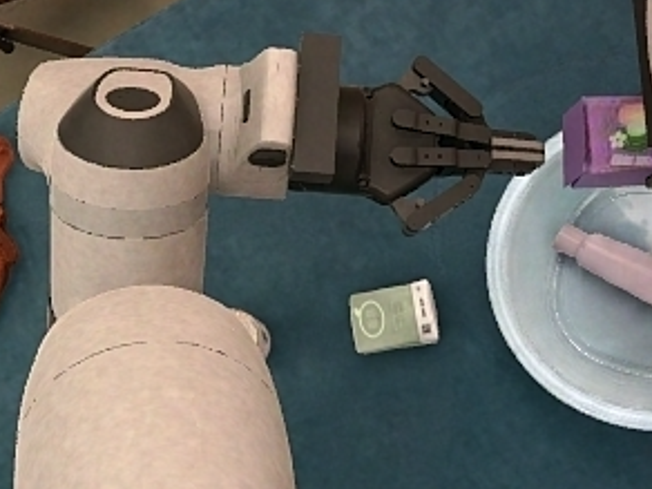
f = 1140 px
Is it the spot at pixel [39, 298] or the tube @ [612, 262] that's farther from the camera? spot at pixel [39, 298]
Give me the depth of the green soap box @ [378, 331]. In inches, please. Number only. 39.7
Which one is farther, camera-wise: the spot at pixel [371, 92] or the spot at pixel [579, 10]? spot at pixel [579, 10]
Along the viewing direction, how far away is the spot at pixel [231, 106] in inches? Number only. 28.8
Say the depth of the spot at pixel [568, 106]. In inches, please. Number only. 40.3
